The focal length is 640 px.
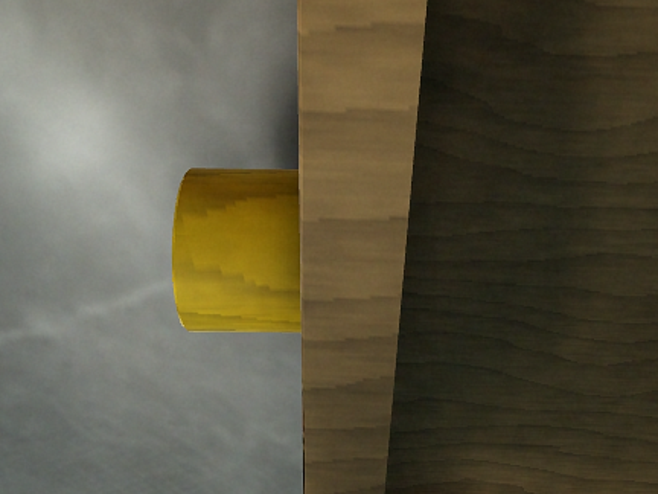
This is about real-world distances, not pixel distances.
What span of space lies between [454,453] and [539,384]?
0.066ft

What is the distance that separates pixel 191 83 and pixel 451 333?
52 millimetres

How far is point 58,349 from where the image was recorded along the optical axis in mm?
108

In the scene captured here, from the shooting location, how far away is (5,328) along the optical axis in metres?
0.106

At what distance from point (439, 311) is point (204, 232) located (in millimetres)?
45

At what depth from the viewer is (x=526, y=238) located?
0.089 metres

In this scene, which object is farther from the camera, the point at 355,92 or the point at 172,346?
the point at 172,346

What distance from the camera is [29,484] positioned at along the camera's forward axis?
0.416 ft

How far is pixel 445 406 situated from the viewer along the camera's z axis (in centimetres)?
10.5

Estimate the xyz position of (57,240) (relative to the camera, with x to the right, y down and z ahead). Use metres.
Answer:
(-0.041, -0.001, 0.096)

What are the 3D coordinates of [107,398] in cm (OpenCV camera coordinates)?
(-4.0, 2.7, 11.4)

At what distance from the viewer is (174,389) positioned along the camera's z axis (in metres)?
0.113

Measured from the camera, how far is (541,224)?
87mm

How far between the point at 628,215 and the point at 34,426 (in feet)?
0.351

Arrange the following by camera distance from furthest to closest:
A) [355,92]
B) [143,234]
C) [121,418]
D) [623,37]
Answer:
[121,418], [143,234], [623,37], [355,92]

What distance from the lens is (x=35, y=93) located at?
8.4cm

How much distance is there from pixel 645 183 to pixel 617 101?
0.013 m

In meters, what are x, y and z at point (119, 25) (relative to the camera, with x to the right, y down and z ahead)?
(-0.026, -0.028, 0.079)

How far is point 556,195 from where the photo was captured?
8.5cm

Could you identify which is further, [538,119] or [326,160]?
[538,119]

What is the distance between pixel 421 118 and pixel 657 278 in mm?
43

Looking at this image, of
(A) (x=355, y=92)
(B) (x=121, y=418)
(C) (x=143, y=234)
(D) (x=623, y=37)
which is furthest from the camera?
(B) (x=121, y=418)

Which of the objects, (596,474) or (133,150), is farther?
(596,474)
